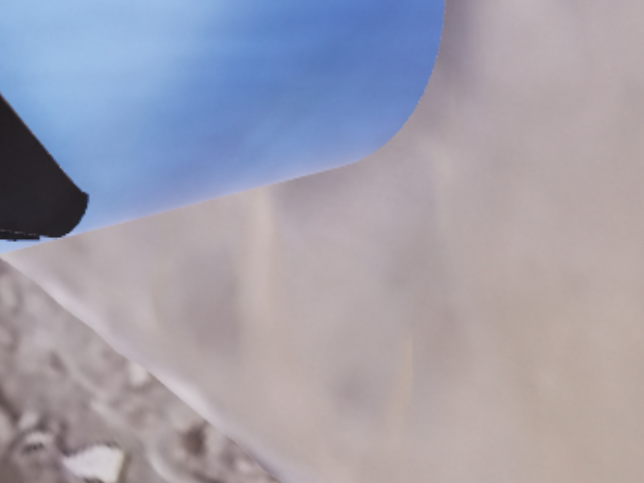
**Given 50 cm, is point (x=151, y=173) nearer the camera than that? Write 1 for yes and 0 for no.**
1

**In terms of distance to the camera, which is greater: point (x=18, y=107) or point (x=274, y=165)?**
The farther one is point (x=274, y=165).

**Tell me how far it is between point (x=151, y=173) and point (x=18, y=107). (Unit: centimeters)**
Roughly 2.9 cm in a straight line.

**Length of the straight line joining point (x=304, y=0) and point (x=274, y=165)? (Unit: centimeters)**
Looks like 2.8 cm.

